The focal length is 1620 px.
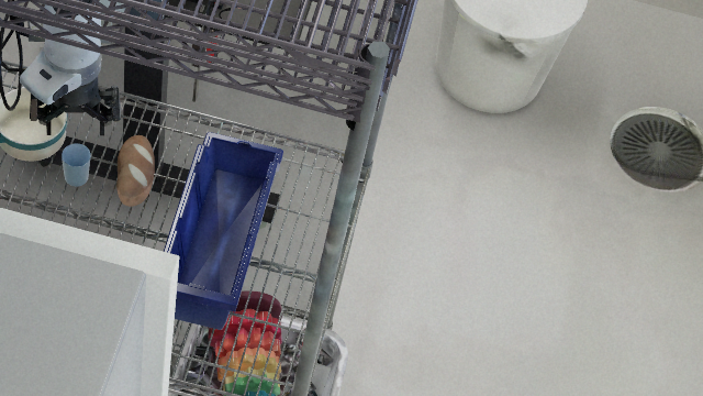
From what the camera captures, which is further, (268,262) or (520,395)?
(520,395)

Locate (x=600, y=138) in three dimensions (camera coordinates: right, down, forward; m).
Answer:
(0.605, -0.146, 3.934)

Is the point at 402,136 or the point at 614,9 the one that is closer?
the point at 402,136

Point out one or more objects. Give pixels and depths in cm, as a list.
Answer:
- light blue cup [70,153]: 279.0 cm
- blue plastic bin [236,215]: 281.3 cm

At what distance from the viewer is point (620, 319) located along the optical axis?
11.977 ft

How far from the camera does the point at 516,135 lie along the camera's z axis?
12.808 ft

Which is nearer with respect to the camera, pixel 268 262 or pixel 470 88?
pixel 268 262

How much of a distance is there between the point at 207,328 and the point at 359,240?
0.552m

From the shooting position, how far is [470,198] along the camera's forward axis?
3.783 metres

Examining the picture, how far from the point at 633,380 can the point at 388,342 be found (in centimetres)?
54.8

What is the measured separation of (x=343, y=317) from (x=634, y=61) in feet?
3.568

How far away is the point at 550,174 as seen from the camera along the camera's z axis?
385.3 cm

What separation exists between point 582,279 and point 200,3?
1967 mm

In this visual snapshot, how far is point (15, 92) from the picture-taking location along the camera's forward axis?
2.836m

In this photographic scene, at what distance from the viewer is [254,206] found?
9.280 ft

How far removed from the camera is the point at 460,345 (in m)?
3.558

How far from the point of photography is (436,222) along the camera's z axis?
3732mm

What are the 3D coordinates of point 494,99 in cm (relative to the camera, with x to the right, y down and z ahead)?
(34.4, -23.6, 387.7)
